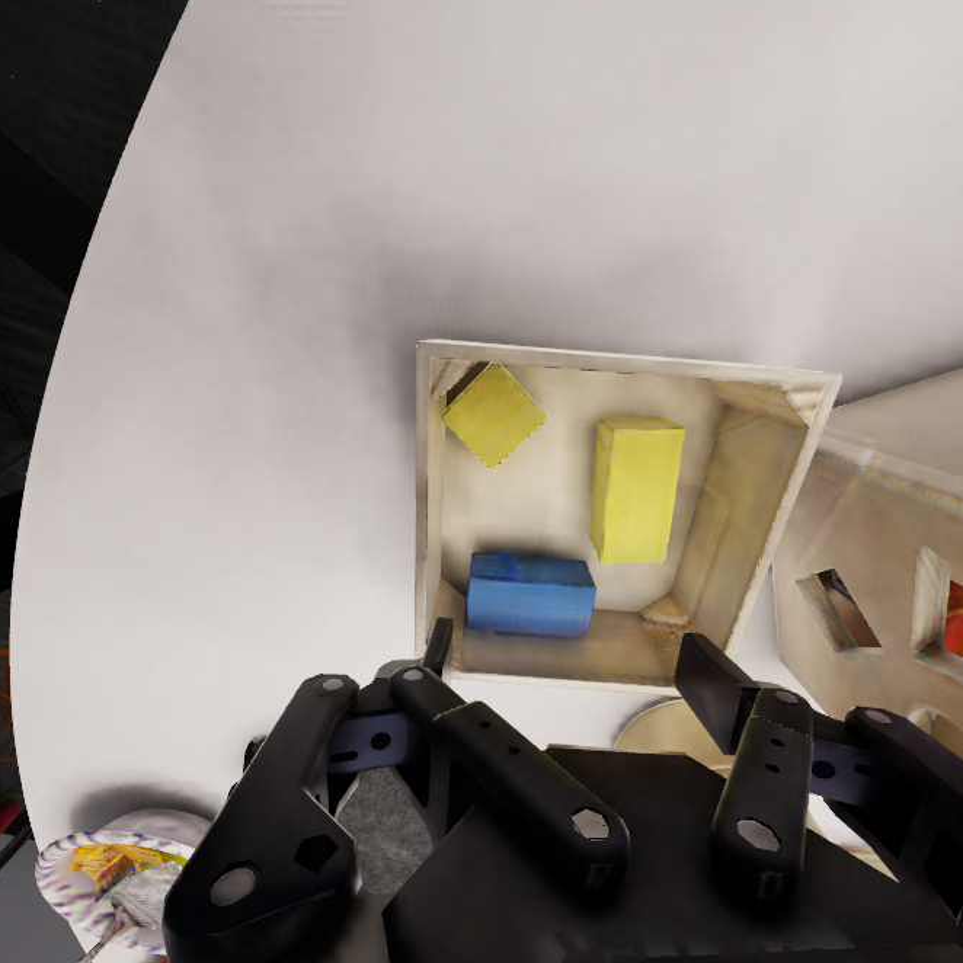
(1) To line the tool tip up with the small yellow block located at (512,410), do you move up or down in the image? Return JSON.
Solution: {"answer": "up"}
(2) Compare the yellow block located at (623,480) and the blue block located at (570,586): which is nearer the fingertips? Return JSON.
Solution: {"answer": "blue block"}
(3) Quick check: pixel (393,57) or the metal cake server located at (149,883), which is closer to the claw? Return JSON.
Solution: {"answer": "pixel (393,57)"}
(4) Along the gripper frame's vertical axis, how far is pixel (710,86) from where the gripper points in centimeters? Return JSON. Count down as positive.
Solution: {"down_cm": -19.1}
